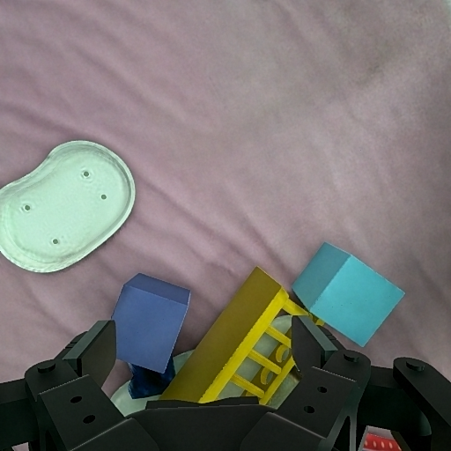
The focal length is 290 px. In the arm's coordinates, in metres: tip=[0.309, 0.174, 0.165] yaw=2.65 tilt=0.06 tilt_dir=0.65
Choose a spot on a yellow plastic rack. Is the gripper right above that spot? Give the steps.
Yellow plastic rack: at (259, 306)
Spot straight below the gripper: (210, 247)
Offset right in the image ~ 0.049 m
Offset up in the image ~ -0.047 m
Image right, in the arm's axes = (cos(yaw), sin(yaw)) = (cos(2.65), sin(2.65)) = (-0.882, 0.472)
Image up, in the arm's axes = (-sin(yaw), cos(yaw)) = (-0.472, -0.882)
Move = offset right * image right + offset up * image up = 0.049 * (-0.882, 0.472) + (-0.047) * (-0.472, -0.882) = (-0.021, 0.065) m
New position = tip + move = (0.309, 0.174) + (-0.021, 0.065) = (0.288, 0.239) m
Distance to move = sqrt((-0.021)**2 + 0.065**2) = 0.068 m
Lined up (within 0.02 m)? 0.068 >= 0.02, so no
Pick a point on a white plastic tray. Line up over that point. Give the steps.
White plastic tray: at (51, 228)
Spot straight below the gripper: (210, 247)
Offset right in the image ~ -0.182 m
Offset up in the image ~ 0.026 m
Image right, in the arm's axes = (cos(yaw), sin(yaw)) = (cos(2.65), sin(2.65)) = (-0.882, 0.472)
Image up, in the arm's axes = (-sin(yaw), cos(yaw)) = (-0.472, -0.882)
Move = offset right * image right + offset up * image up = -0.182 * (-0.882, 0.472) + 0.026 * (-0.472, -0.882) = (0.148, -0.109) m
New position = tip + move = (0.309, 0.174) + (0.148, -0.109) = (0.457, 0.065) m
Distance to move = sqrt(0.148**2 + (-0.109)**2) = 0.184 m
Lined up before the move (within 0.02 m)? 0.184 >= 0.02, so no
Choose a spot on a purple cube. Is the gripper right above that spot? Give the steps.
Purple cube: at (158, 319)
Spot straight below the gripper: (210, 247)
Offset right in the image ~ -0.052 m
Offset up in the image ~ -0.056 m
Image right, in the arm's axes = (cos(yaw), sin(yaw)) = (cos(2.65), sin(2.65)) = (-0.882, 0.472)
Image up, in the arm's axes = (-sin(yaw), cos(yaw)) = (-0.472, -0.882)
Move = offset right * image right + offset up * image up = -0.052 * (-0.882, 0.472) + (-0.056) * (-0.472, -0.882) = (0.072, 0.025) m
New position = tip + move = (0.309, 0.174) + (0.072, 0.025) = (0.381, 0.199) m
Distance to move = sqrt(0.072**2 + 0.025**2) = 0.076 m
Lined up (within 0.02 m)? 0.076 >= 0.02, so no
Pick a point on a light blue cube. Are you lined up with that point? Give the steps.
Light blue cube: at (365, 292)
Spot straight below the gripper: (210, 247)
Offset right in the image ~ 0.154 m
Offset up in the image ~ -0.033 m
Image right, in the arm's axes = (cos(yaw), sin(yaw)) = (cos(2.65), sin(2.65)) = (-0.882, 0.472)
Image up, in the arm's axes = (-sin(yaw), cos(yaw)) = (-0.472, -0.882)
Move = offset right * image right + offset up * image up = 0.154 * (-0.882, 0.472) + (-0.033) * (-0.472, -0.882) = (-0.120, 0.102) m
New position = tip + move = (0.309, 0.174) + (-0.120, 0.102) = (0.189, 0.276) m
Distance to move = sqrt((-0.120)**2 + 0.102**2) = 0.157 m
Lined up (within 0.02 m)? 0.157 >= 0.02, so no
